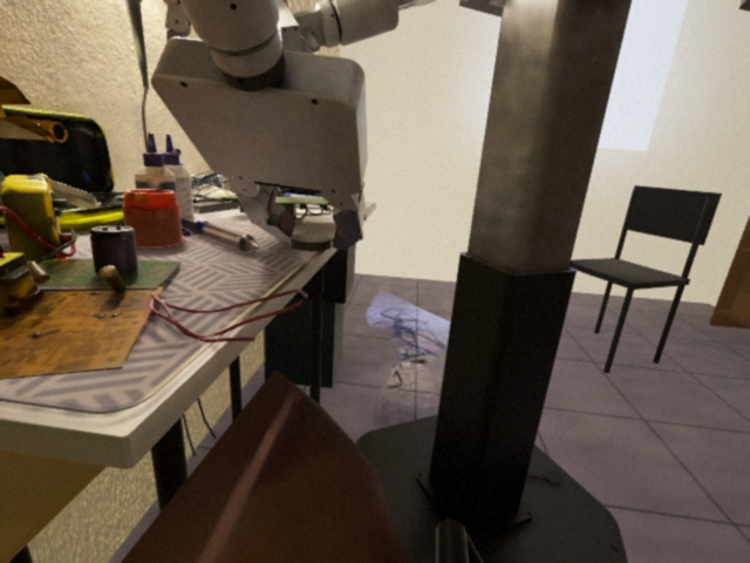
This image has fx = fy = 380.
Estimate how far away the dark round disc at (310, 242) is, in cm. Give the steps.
True size ≈ 5.6 cm
Edges: (289, 242), (331, 242)
Size in the image = 331 - 289 = 42 px
Depth = focal length · true size / size in the image = 380 · 5.6 / 42 = 50.7 cm
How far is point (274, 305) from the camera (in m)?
0.342
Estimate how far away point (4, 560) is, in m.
0.193
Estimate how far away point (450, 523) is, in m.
0.404
